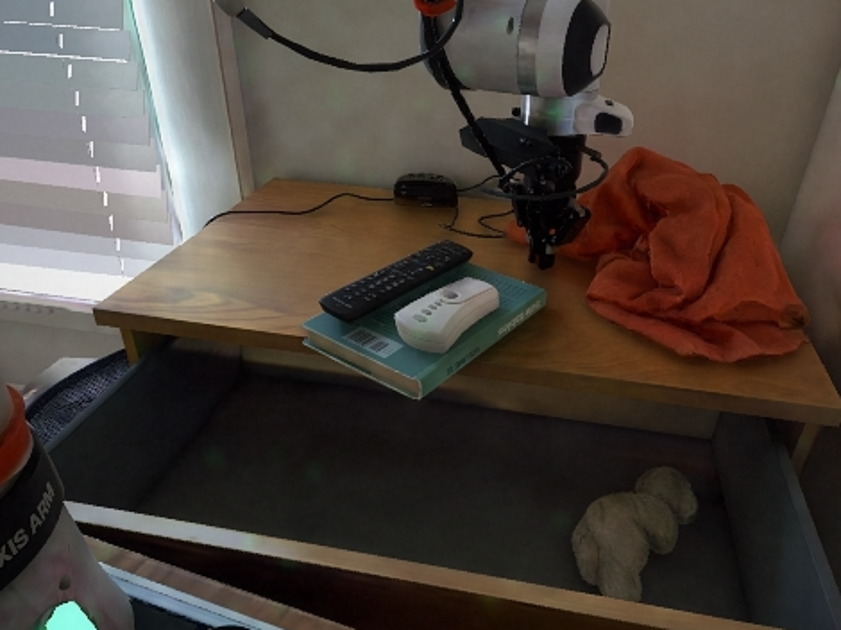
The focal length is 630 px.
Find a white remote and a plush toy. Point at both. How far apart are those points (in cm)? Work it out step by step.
White remote: pixel (458, 299), depth ~ 64.1 cm
Plush toy: pixel (621, 530), depth ~ 68.1 cm
Difference across the image ~ 30.2 cm
Depth difference = 68.1 - 64.1 = 4.0 cm
Straight-line distance = sqrt(difference across the image**2 + depth difference**2) = sqrt(30.2**2 + 4.0**2) = 30.5 cm
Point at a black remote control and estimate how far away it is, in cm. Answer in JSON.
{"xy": [383, 296], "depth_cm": 66.4}
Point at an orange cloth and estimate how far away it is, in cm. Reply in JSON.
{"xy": [657, 263], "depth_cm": 71.4}
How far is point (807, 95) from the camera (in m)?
0.931
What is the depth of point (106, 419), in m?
0.691
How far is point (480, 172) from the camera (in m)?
1.068
